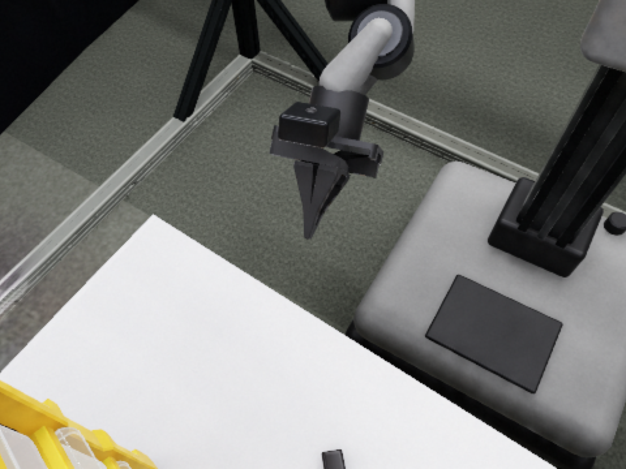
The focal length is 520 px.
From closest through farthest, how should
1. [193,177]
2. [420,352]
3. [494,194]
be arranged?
1. [420,352]
2. [494,194]
3. [193,177]

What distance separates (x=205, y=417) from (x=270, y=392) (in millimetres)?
63

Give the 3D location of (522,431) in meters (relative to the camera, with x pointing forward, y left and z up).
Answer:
(0.972, -0.375, -0.356)

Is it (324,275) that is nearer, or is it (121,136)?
(324,275)

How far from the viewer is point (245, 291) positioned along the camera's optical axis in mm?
536

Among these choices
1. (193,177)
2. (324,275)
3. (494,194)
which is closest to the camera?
(494,194)

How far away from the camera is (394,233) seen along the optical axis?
1.328 meters

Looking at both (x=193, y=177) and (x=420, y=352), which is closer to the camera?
(x=420, y=352)

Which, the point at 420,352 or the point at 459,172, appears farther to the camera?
the point at 459,172

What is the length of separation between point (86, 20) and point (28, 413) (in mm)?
1759

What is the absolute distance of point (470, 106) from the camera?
1.549 meters

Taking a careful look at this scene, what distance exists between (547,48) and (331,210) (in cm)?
89.2

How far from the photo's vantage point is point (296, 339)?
50.8 cm

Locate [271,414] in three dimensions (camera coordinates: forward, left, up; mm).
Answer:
(470, 37, -163)

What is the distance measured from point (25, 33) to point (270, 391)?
59.56 inches

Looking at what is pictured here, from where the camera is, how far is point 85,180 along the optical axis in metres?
1.433

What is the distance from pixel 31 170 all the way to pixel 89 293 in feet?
3.660

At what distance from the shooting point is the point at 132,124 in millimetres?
1542

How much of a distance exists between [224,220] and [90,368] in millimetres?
877

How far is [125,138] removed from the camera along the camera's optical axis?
1.512 meters

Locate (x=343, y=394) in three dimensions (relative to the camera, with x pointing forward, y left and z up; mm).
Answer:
(479, -27, -146)

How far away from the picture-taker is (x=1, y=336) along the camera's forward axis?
1191 mm

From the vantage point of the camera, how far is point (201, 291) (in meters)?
0.536
